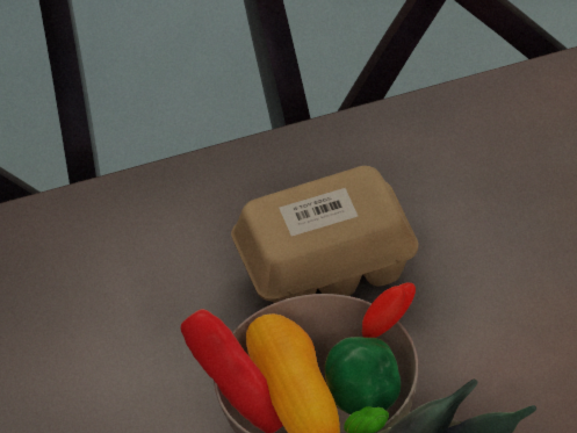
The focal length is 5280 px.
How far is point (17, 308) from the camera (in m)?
4.508
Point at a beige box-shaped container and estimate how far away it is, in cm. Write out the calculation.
Pixel: (312, 226)
Endpoints: (243, 265), (404, 215)
Size in the image = √((404 - 243)² + (265 - 215)²) = 169 px
Actual size ≈ 14.3 cm
Depth = focal length × actual size / size in the image = 5280 × 14.3 / 169 = 446.8 cm
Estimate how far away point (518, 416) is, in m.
4.265
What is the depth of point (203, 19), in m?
5.771
